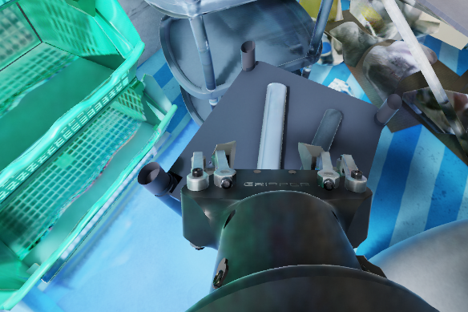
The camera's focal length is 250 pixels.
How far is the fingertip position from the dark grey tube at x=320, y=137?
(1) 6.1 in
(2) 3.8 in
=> 1
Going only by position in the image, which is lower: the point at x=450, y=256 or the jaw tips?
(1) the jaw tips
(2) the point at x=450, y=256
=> 2
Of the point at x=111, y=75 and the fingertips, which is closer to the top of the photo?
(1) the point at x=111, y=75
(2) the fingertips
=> 1
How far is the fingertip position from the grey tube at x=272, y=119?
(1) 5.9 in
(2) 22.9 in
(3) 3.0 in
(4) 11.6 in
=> 1
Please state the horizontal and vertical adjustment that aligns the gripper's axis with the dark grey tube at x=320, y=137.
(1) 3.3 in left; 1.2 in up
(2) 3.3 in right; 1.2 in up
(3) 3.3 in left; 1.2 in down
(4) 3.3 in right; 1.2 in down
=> 4
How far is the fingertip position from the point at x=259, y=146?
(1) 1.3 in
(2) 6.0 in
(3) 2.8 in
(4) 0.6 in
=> 2
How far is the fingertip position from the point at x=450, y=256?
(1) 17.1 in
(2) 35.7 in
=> 1
